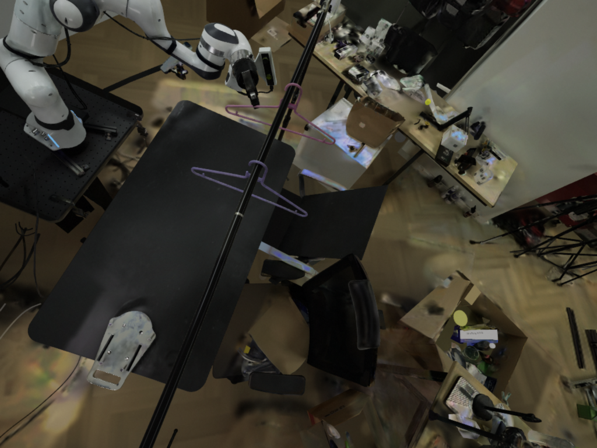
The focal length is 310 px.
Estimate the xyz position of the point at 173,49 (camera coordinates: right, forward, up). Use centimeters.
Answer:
(-41.6, 102.0, 58.1)

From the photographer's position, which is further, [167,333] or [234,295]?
[234,295]

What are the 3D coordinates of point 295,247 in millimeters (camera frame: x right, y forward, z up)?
(-18, 1730, -130)

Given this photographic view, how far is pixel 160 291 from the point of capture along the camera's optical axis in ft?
4.317

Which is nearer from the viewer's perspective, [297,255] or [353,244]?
[353,244]

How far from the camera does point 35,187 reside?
47.80 inches

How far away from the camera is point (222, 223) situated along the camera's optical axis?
1494 millimetres

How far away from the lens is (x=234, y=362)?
5.189 ft

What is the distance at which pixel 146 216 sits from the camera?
1.411m

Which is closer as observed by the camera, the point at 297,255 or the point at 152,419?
the point at 152,419

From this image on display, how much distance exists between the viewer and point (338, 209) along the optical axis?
66.50 inches

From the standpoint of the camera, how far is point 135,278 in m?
1.308

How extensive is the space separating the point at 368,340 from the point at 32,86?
4.575ft

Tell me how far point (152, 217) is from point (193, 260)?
0.905ft

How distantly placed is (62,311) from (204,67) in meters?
1.076

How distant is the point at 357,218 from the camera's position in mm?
1555

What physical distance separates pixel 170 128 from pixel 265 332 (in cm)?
117.6
